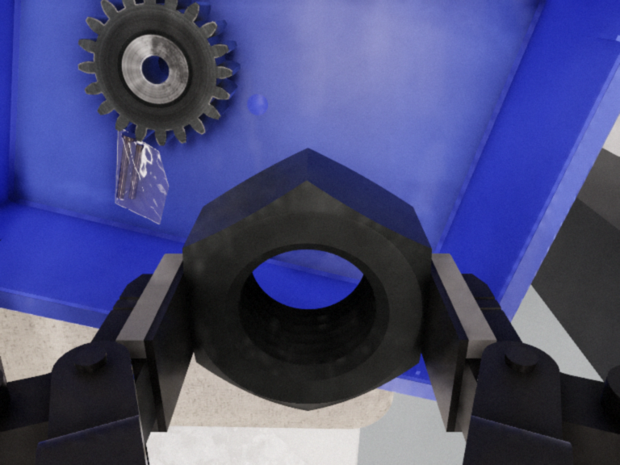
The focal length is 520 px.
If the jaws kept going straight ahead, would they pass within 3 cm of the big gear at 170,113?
No
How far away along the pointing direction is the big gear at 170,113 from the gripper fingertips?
0.065 m
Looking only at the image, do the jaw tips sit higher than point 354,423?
Yes
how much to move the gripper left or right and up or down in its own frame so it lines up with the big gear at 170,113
Left by 0.046 m; up by 0.030 m
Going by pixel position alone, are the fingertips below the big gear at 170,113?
Yes
